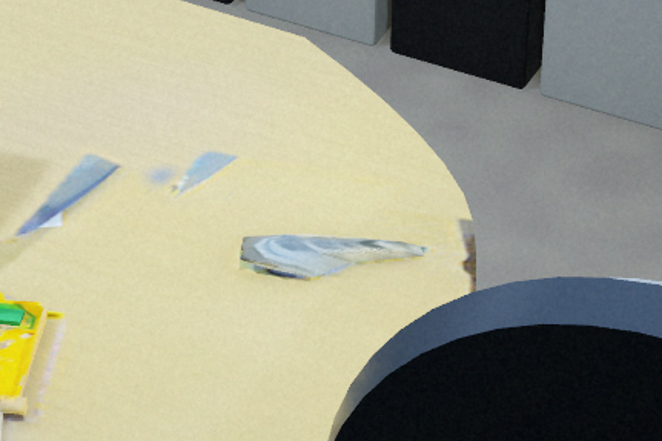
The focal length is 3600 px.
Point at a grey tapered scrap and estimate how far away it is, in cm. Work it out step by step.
Position in the image: (284, 258)
Edge pixels: (239, 255), (425, 255)
Size in pixels = 425 − 239 = 186 px
Real size ≈ 17.1 cm
Distance from the camera = focal length × real size / size in pixels = 3600 × 17.1 / 186 = 331.0 cm
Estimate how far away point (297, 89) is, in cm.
348.8
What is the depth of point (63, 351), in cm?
314.9
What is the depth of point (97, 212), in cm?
331.8
